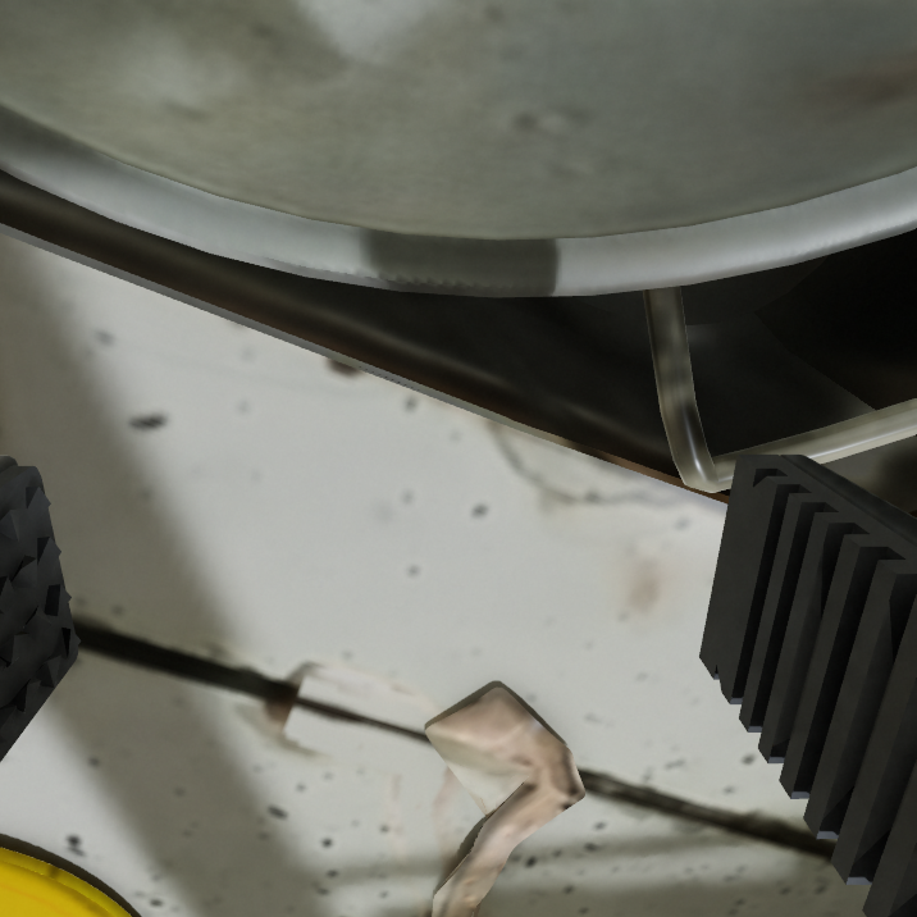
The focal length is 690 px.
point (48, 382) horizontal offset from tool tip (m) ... left 0.075
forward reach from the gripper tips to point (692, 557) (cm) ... 7.9
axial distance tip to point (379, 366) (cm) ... 8.8
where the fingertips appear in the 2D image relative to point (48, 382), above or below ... below
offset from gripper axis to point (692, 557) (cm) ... right 6.7 / down 4.2
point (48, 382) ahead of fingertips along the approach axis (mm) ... 80
